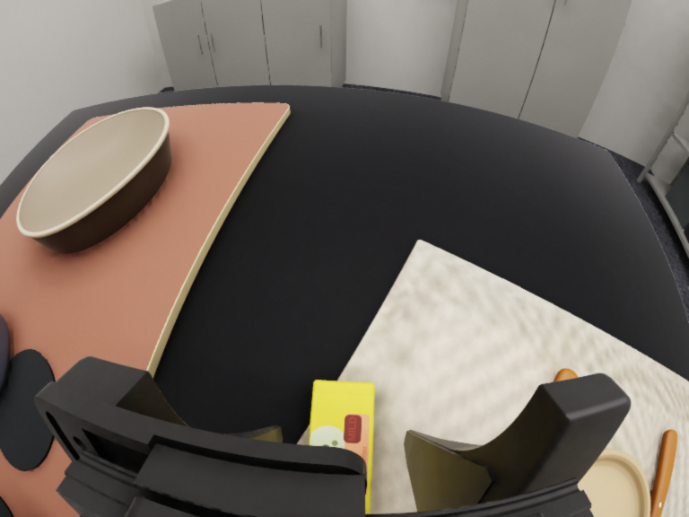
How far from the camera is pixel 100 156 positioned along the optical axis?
273 millimetres

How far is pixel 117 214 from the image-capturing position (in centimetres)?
21.7

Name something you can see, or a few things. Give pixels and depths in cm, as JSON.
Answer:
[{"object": "dish", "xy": [89, 199], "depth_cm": 23.0}]

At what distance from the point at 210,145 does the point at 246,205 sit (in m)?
0.105

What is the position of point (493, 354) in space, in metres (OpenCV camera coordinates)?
(0.099, 0.064, 0.182)

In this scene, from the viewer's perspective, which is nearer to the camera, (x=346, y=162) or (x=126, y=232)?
(x=126, y=232)

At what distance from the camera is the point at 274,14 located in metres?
1.318

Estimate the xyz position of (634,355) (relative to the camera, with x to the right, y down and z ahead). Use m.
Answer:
(0.247, 0.083, 0.170)

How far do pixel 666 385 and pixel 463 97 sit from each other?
177.3 cm

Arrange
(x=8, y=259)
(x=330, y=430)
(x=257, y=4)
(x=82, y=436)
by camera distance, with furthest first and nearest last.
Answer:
(x=257, y=4) → (x=8, y=259) → (x=330, y=430) → (x=82, y=436)

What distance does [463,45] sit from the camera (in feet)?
4.179

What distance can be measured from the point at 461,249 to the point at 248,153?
221 millimetres

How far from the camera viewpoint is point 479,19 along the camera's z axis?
1.129 meters

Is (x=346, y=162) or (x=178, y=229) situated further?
(x=346, y=162)

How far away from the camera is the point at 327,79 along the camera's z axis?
1627 mm

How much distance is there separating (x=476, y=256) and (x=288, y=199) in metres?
0.167

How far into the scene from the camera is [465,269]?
221 mm

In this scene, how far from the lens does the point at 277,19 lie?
4.396ft
